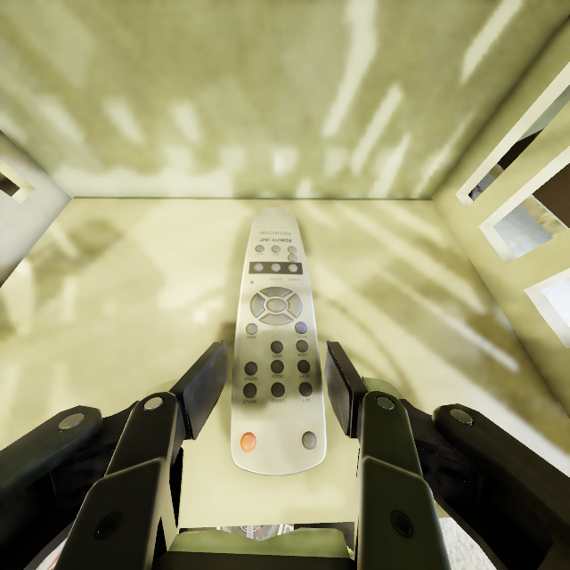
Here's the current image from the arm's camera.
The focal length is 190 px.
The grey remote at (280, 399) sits 0.096 metres from the camera.
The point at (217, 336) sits 0.127 metres from the camera.
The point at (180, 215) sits 0.183 metres from the camera.
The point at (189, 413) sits 0.068 metres from the camera.
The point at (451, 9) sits 0.104 metres from the camera.
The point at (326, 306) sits 0.139 metres from the camera.
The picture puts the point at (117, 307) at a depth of 0.135 metres.
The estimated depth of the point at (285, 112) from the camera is 0.140 metres.
